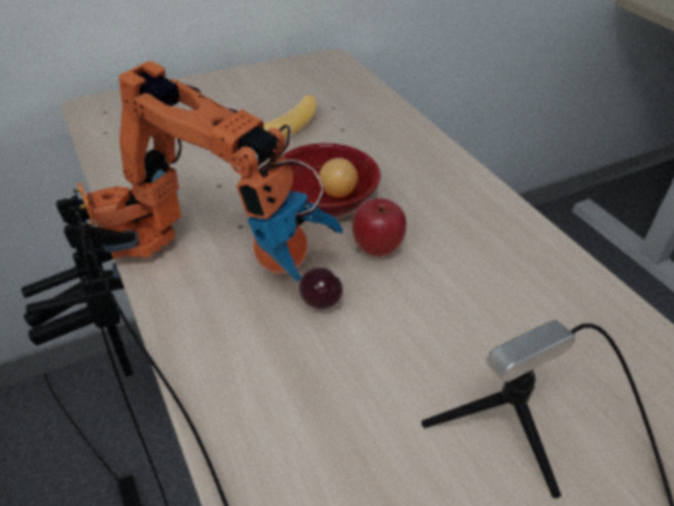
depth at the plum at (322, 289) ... 72 cm.
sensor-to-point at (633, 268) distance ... 191 cm.
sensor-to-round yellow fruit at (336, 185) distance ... 90 cm.
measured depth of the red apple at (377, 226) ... 79 cm.
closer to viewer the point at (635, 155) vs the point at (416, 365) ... The point at (416, 365).
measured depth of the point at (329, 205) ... 83 cm.
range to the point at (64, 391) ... 154 cm.
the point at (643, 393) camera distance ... 67 cm.
